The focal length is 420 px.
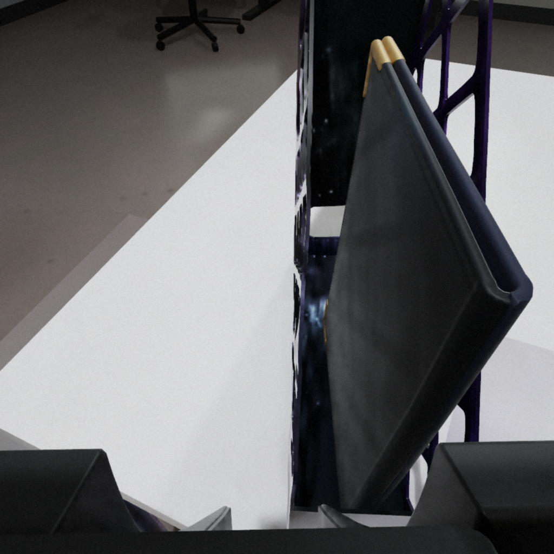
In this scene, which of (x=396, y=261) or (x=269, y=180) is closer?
(x=396, y=261)

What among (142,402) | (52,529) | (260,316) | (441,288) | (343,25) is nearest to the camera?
(52,529)

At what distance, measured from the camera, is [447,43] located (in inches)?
8.32

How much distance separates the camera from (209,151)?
1945 mm

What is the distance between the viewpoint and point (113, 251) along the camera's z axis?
1.507 m

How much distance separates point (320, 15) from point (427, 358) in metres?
0.224

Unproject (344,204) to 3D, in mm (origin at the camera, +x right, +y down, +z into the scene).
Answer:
(57, -62, 358)

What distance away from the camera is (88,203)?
1695mm

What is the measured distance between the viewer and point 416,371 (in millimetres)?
131

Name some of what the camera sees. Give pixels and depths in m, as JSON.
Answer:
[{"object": "black notebook", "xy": [448, 288], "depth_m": 0.108}]

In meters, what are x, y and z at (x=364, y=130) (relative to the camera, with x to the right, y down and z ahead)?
(0.043, -0.071, 0.205)

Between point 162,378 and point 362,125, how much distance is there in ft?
0.744

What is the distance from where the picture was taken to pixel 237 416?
29.8 centimetres

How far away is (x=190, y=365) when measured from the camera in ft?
1.072

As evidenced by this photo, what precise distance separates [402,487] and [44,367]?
272 millimetres

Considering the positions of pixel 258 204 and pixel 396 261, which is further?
pixel 258 204

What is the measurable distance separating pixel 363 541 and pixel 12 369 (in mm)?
363

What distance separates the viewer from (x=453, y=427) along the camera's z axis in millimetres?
291
